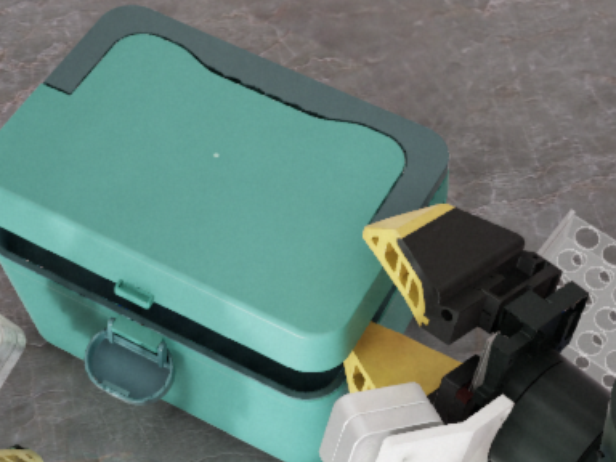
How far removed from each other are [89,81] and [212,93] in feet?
0.214

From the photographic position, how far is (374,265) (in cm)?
69.5

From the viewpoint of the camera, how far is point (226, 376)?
2.412 ft

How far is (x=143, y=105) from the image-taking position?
0.747 meters

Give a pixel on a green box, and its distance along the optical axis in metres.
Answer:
[125,191], 0.712 metres

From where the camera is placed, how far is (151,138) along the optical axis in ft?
2.406

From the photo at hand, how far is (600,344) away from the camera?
861 millimetres

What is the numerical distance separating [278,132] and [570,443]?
0.233 meters

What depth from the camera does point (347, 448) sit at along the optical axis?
58.6 cm

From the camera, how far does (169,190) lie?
28.11 inches

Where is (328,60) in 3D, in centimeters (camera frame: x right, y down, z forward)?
(1.3, -11.3, 96.0)

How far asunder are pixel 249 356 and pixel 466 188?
22.5cm

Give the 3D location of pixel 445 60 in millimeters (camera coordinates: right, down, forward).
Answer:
(91, -113, 958)

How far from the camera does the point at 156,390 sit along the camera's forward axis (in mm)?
742
